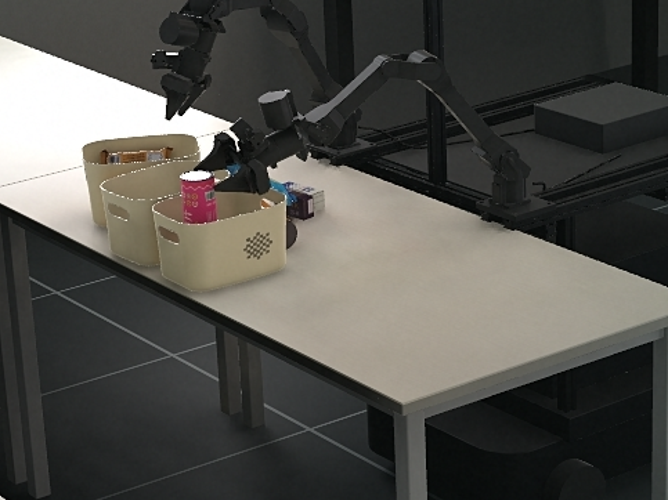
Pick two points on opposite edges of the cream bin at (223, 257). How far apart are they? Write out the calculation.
Real span ≈ 25.2 cm
Opposite edges: (158, 245), (286, 236)
Span in pixels = √((286 - 158)² + (245 - 236)²) = 128 px
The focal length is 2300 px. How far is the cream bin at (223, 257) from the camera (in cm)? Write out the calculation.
Depth = focal length · real span / span in pixels = 2300 · 25.2 / 128 = 452.8 cm
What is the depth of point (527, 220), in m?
4.713
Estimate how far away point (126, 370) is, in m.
6.087
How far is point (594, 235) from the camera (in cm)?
528.6
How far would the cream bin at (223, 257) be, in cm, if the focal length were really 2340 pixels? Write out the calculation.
Depth = focal length · real span / span in pixels = 2340 · 25.2 / 128 = 460.7 cm
